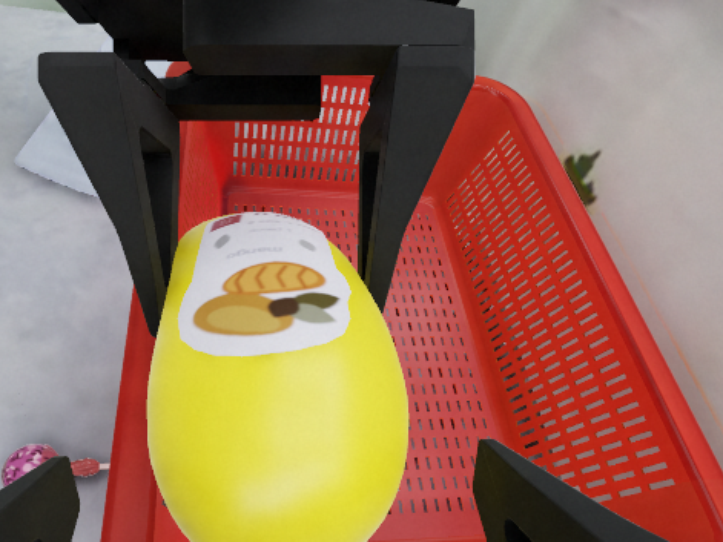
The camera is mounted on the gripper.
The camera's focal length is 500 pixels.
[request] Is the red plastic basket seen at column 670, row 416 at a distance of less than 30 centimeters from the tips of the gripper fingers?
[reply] Yes
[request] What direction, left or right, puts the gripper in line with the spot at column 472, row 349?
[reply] Right
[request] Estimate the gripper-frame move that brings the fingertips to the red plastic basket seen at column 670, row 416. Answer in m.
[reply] Right 0.185 meters, down 0.078 meters, forward 0.108 meters
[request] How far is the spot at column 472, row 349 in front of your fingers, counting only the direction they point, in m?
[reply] 0.229 meters
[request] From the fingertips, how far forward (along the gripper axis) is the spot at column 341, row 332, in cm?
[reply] 1.4 centimeters
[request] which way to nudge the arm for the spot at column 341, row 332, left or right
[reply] Right
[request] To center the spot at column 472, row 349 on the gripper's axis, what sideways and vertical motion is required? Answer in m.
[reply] Right 0.138 meters, down 0.114 meters
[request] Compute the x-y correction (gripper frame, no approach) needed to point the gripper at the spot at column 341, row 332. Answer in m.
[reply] Right 0.014 meters, up 0.025 meters
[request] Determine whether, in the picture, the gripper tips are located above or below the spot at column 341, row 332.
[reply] Below
